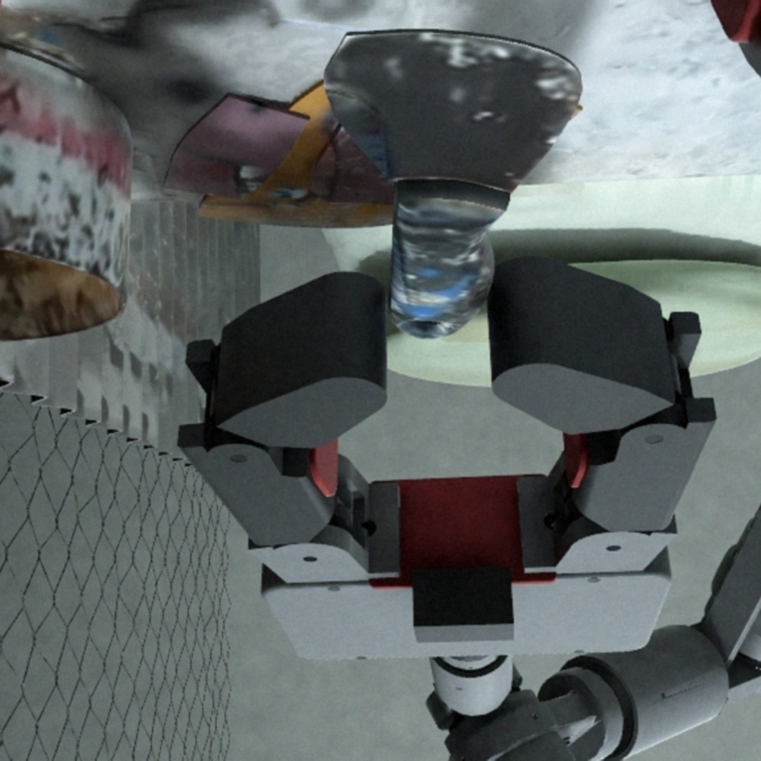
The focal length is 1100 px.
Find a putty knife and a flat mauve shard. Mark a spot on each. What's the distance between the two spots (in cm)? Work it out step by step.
Putty knife: at (471, 94), depth ~ 21.9 cm
Flat mauve shard: at (256, 138), depth ~ 47.7 cm
Difference in the image plane ~ 8.4 cm
Depth difference = 47.7 - 21.9 = 25.8 cm
Straight-line distance = sqrt(difference in the image plane**2 + depth difference**2) = sqrt(8.4**2 + 25.8**2) = 27.1 cm
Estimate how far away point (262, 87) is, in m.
0.440
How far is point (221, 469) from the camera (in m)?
0.370
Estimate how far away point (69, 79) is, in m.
0.415
